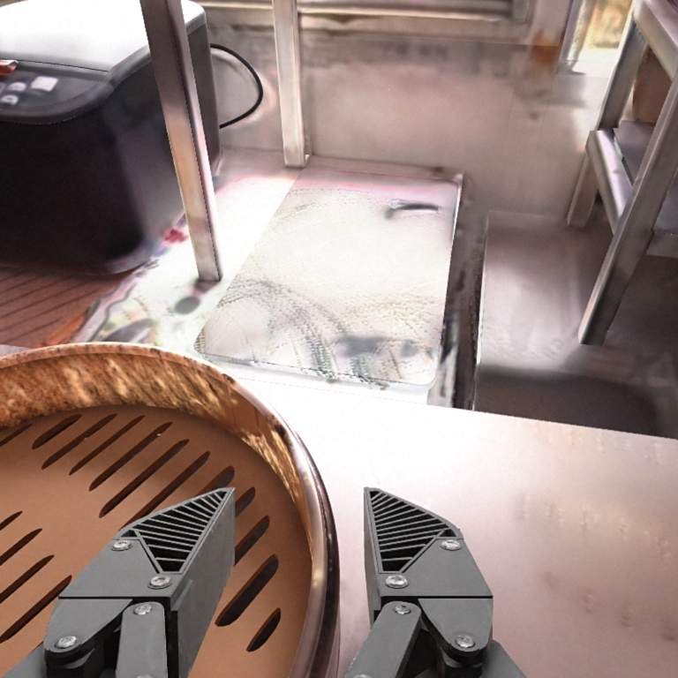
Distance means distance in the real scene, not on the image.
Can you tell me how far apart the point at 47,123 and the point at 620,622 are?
54.6cm

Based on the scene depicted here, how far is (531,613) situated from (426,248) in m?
0.48

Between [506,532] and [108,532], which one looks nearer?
[108,532]

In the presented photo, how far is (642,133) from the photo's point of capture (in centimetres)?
70.8

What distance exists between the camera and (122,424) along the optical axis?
265mm

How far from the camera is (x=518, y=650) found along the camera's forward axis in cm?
22.1

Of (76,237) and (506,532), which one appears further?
(76,237)

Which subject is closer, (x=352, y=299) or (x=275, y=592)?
(x=275, y=592)

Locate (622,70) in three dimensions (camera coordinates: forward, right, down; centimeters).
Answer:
(67.6, 34.4, -32.6)

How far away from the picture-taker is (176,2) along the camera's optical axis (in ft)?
1.48

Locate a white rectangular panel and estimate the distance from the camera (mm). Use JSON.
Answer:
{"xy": [383, 280], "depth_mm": 613}

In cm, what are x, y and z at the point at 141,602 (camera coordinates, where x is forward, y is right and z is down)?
(11.7, -4.1, 5.5)

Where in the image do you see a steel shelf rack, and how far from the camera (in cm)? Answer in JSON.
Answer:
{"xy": [638, 143], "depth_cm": 68.8}

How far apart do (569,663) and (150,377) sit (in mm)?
212

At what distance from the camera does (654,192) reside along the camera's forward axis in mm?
510

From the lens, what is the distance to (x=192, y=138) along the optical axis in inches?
20.20

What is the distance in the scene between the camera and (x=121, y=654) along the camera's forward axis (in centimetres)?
9.6

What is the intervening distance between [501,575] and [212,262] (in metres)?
0.46

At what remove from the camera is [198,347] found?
0.54m
